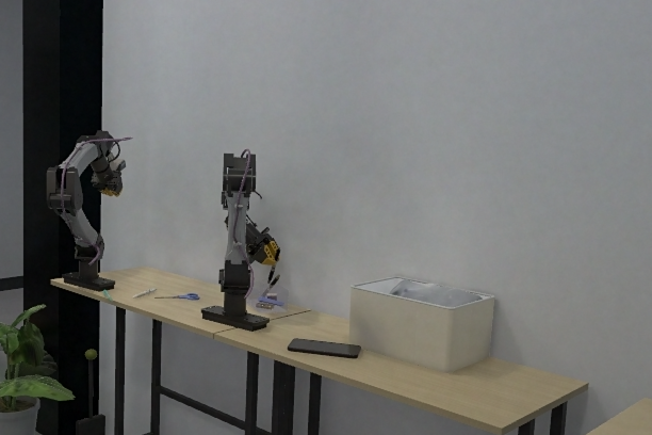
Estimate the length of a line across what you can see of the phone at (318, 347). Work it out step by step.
Real size: about 17.3 cm
Edges: (289, 344), (360, 352)
Size in pixels = sqrt((360 - 289)^2 + (352 - 344)^2) = 71 px
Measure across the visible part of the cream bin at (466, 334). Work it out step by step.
Real size: about 34.2 cm
Edges: (350, 310), (491, 338)
Size in pixels = sqrt((491 - 350)^2 + (338 - 310)^2) = 144 px
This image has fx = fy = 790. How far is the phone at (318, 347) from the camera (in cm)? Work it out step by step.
Distance = focal length * real size / size in pixels = 790 * 17.3 / 71 = 192.5 cm
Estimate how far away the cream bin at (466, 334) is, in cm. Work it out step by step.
Distance = focal length * real size / size in pixels = 790 * 34.2 / 144 = 187.6 cm
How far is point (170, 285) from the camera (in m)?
2.63
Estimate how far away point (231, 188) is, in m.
2.15
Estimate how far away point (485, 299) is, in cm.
188.7
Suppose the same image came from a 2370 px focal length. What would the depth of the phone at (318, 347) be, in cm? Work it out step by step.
Distance = focal length * real size / size in pixels = 2370 * 17.3 / 71 = 577.5 cm
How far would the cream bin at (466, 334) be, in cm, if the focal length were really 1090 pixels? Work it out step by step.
Distance = focal length * real size / size in pixels = 1090 * 34.2 / 144 = 258.9 cm
